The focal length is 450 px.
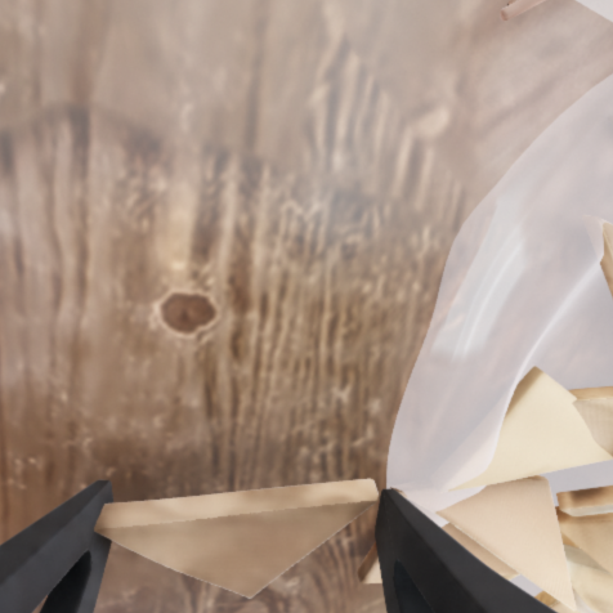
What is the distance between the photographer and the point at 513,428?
0.457ft

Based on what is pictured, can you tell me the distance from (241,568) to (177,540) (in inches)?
0.77

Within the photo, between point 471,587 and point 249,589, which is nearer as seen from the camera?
point 471,587

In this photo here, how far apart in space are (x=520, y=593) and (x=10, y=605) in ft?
0.238

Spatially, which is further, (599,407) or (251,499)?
(599,407)

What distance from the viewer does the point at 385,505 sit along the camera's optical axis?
3.91 inches

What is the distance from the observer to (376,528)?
0.105 m

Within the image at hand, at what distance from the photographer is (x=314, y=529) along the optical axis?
0.102 meters

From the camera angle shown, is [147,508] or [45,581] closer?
[45,581]

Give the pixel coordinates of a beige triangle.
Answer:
[529,524]

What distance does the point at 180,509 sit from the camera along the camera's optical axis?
93 millimetres

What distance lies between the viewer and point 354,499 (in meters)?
0.101

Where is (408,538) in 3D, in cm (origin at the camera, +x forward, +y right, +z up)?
(8.4, 1.9, -4.4)

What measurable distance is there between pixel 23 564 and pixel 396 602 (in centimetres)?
7.0

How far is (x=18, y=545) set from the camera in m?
0.065

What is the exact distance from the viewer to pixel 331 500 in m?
0.100

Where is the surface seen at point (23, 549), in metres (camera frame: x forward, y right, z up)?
(0.064, -0.044, -0.038)

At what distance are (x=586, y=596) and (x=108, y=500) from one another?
6.14 inches

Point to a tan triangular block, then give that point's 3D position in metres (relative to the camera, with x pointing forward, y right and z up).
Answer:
(179,536), at (0.092, -0.028, -0.050)
